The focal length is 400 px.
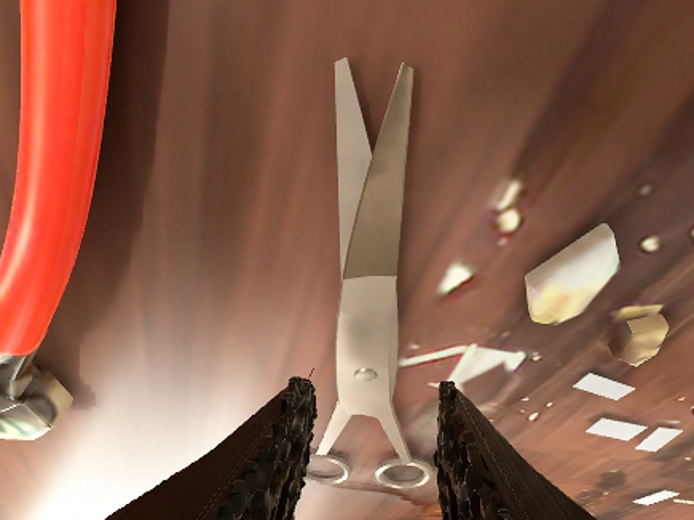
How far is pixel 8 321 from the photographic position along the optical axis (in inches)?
3.88

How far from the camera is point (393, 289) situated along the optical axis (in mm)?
100

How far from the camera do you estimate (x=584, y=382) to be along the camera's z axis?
4.78 inches

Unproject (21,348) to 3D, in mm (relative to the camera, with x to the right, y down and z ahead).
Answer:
(-75, 20, 107)

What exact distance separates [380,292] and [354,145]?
4.0 centimetres

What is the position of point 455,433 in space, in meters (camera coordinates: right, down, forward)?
(0.021, 0.032, 0.074)

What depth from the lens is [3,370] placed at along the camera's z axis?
0.400 feet

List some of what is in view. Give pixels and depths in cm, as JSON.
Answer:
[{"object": "white offcut", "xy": [618, 391], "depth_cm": 12.3}, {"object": "silver steel scissors", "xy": [358, 334], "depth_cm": 11.2}, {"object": "red handled pliers", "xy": [66, 37], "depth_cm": 6.0}]

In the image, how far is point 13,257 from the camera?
0.087 meters

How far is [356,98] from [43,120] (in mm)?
49

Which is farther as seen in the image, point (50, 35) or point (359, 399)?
point (359, 399)

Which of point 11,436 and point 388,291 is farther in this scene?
point 11,436

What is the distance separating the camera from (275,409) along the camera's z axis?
0.262 feet

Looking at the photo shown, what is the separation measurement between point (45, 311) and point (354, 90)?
86mm

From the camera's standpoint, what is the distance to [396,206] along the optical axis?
0.271 feet

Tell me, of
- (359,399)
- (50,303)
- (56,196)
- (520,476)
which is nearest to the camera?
(520,476)

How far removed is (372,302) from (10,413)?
122 millimetres

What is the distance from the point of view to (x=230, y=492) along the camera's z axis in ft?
0.183
